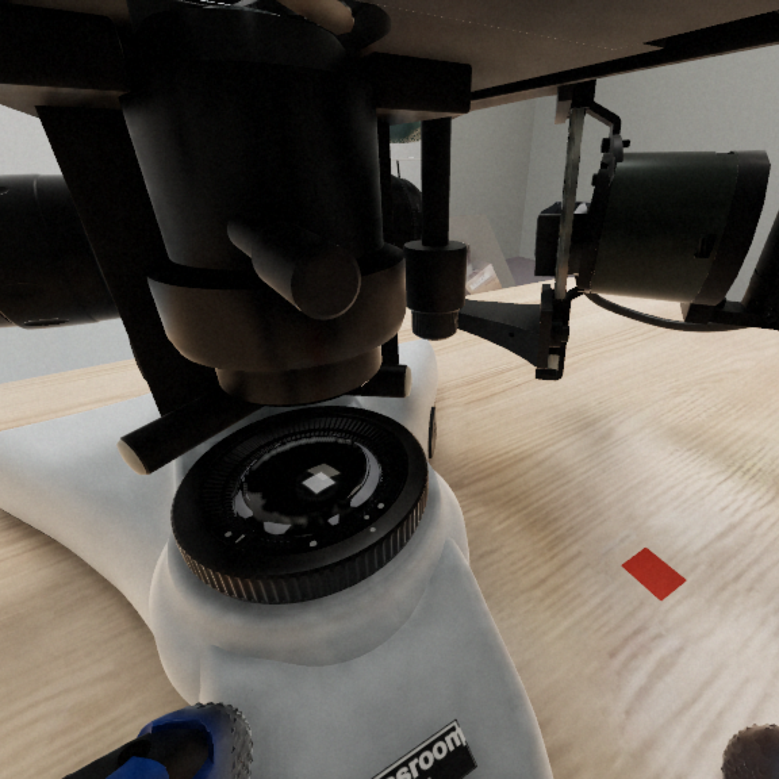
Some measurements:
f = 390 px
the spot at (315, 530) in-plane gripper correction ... Left 3 cm, up 2 cm
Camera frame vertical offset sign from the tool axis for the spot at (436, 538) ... Up
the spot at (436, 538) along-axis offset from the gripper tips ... 4 cm
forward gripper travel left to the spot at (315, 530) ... 3 cm
